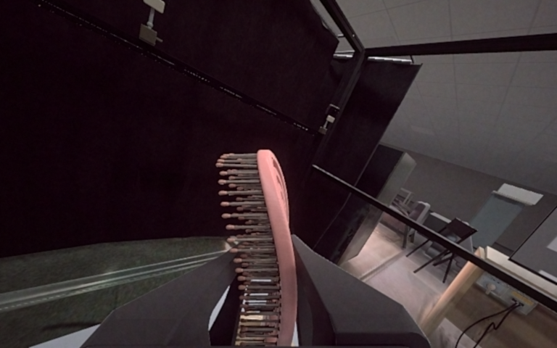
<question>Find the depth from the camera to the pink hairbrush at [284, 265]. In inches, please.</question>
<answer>2.6 inches</answer>
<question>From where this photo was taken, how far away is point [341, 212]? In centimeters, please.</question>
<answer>146.7 centimeters</answer>
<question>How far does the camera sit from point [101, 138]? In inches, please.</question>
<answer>28.5 inches</answer>
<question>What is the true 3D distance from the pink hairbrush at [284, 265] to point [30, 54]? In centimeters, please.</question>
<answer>99.5 centimeters</answer>
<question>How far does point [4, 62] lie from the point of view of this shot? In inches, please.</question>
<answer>20.7 inches</answer>
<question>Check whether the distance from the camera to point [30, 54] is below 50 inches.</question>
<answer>Yes</answer>
